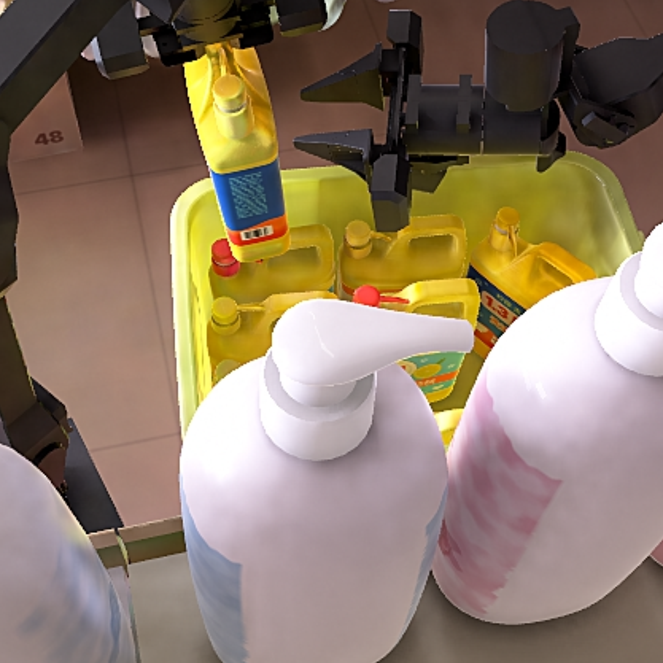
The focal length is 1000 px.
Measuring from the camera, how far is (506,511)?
362 mm

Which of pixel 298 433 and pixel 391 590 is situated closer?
pixel 298 433

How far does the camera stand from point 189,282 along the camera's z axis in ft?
3.42

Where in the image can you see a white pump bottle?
(261, 576)

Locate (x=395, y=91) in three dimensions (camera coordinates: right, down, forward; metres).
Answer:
(0.053, -0.202, 0.847)

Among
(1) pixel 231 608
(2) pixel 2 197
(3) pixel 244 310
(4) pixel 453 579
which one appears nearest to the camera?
(1) pixel 231 608

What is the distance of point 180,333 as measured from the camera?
1.00 metres

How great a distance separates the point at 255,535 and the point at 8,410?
21.80 inches

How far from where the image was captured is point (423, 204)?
117.4 cm

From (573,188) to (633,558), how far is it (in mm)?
828

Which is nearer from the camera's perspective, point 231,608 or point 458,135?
point 231,608

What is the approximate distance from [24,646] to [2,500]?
0.05 meters

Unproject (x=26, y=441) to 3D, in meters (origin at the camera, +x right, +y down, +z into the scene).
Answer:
(-0.254, 0.091, 0.826)

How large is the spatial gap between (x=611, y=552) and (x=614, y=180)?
0.82 meters

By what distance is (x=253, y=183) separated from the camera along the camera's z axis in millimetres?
912

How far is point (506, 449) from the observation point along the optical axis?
0.34 m

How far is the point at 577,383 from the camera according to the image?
314 mm

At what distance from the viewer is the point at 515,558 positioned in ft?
1.27
